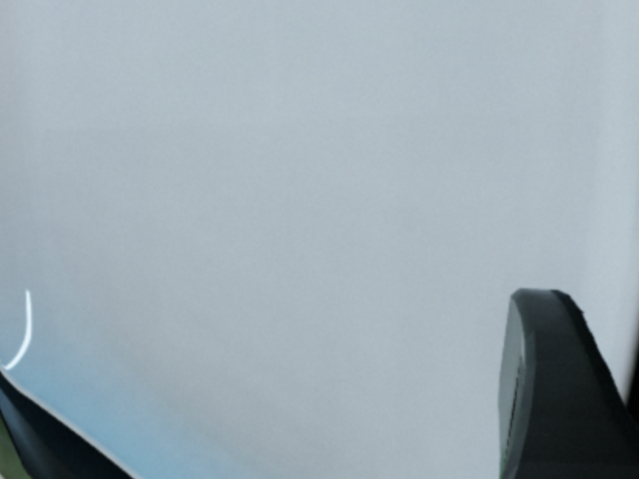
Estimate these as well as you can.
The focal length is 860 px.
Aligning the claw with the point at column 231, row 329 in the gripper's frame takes 0.069 m left and 0.067 m down.
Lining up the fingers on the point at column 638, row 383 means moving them 0.015 m right and 0.032 m down.
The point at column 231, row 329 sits 0.137 m from the gripper's fingertips.
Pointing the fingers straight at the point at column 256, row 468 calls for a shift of 0.062 m left and 0.106 m down.
